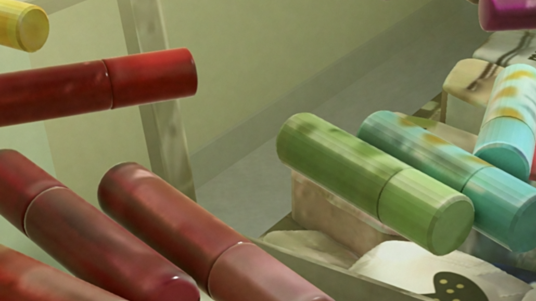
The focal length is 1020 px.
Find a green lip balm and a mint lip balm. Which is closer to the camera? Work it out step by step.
Green lip balm: pixel (345, 161), depth ~ 28.5 cm
Mint lip balm: pixel (527, 84), depth ~ 33.0 cm
Comparison: 28.5 < 33.0
Answer: green lip balm
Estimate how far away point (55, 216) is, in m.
0.255
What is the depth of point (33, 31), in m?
0.383
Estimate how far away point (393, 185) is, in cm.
27.3
